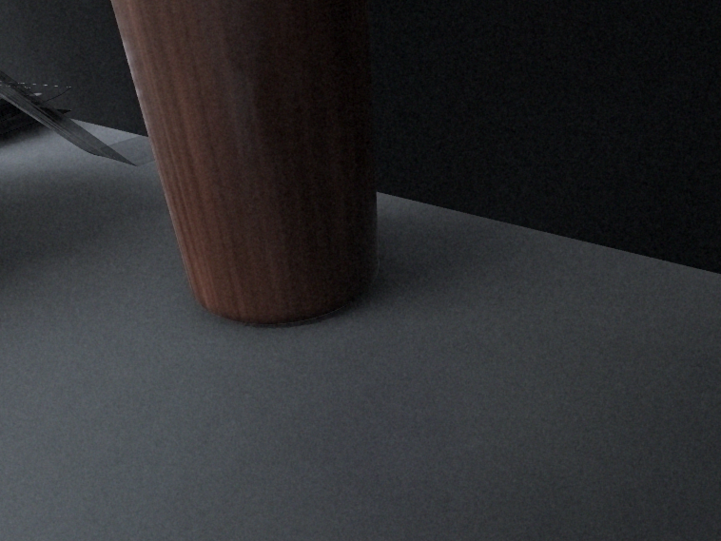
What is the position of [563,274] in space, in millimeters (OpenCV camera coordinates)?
(83, 2, 214)

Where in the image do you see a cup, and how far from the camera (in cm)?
[224, 71], 14.9 cm

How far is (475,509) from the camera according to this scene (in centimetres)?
12.6

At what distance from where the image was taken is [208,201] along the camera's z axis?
17.1cm

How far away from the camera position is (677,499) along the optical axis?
0.409ft

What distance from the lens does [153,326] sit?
19.9 centimetres

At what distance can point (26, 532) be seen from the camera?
12.9 cm

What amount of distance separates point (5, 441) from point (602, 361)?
0.182 meters

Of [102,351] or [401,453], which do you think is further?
[102,351]

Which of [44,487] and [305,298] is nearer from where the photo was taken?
[44,487]

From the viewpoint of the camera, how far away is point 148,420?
15.8cm

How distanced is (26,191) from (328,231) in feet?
0.770

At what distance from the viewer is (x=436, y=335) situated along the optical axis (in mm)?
185

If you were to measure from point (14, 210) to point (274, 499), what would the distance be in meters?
0.252

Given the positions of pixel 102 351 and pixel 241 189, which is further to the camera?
pixel 102 351

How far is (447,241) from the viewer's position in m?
0.243

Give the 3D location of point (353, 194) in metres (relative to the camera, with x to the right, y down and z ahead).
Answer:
(-0.002, -0.026, 0.183)
